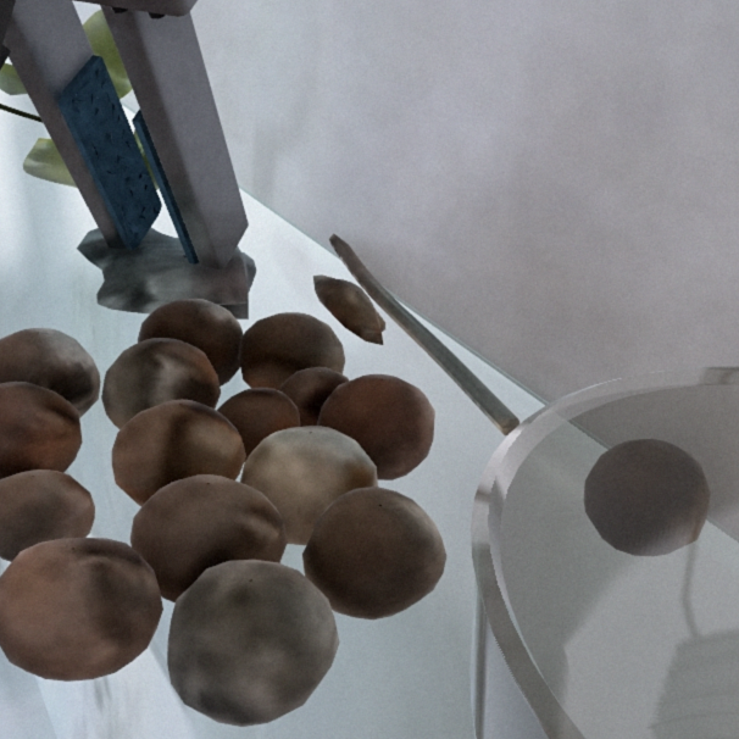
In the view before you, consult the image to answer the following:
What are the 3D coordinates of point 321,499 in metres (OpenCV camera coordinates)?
(-0.008, 0.022, 0.156)

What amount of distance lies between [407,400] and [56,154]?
228mm

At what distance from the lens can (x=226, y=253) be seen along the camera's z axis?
0.263 meters

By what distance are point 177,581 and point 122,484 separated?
32mm

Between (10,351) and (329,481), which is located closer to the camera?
(329,481)

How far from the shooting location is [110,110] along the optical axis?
0.245m

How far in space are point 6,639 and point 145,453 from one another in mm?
44

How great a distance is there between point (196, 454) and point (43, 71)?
111 mm

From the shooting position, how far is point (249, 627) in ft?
0.392

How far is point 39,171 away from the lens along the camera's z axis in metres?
0.336

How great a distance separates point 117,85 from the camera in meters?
0.375

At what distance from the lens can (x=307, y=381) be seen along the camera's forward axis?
0.193m

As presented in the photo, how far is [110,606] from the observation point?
0.124m

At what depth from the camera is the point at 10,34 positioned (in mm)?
214

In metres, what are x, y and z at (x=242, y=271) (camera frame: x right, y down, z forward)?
(-0.035, -0.027, 0.265)

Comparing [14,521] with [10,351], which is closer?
[14,521]

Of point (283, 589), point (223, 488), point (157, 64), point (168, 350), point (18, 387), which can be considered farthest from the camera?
point (157, 64)
